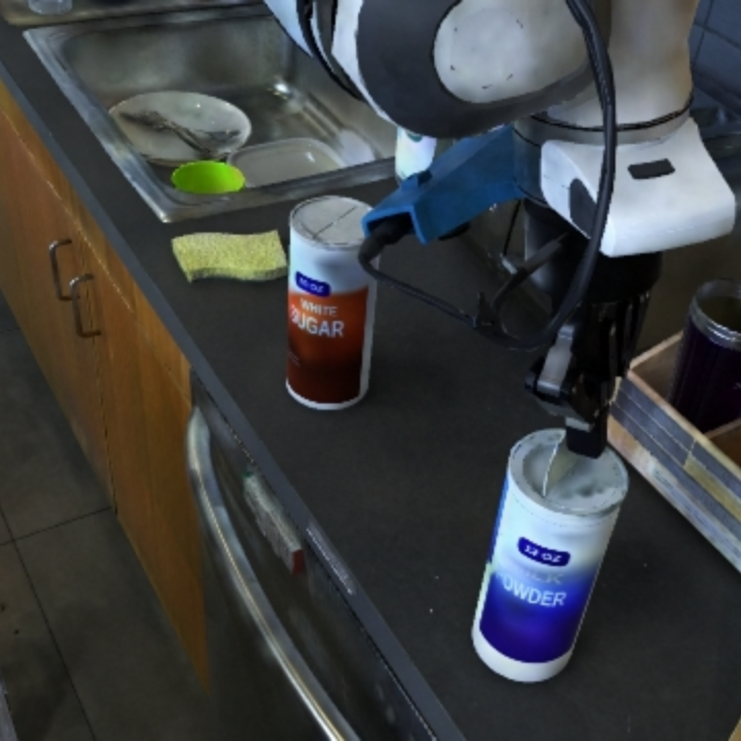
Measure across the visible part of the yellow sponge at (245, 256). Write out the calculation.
Real span ≈ 11.0 cm
Endpoints: (177, 260), (283, 254)
Span in pixels = √((283 - 177)² + (260 - 254)²) = 106 px
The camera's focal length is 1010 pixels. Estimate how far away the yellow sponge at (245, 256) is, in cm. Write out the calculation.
Distance = focal length · real span / span in pixels = 1010 · 11.0 / 106 = 104.8 cm
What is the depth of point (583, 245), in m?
0.511
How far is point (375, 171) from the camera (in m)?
1.258
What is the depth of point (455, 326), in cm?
104.8
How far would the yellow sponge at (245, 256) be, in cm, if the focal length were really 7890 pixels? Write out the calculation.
Distance = focal length · real span / span in pixels = 7890 · 11.0 / 106 = 818.8 cm
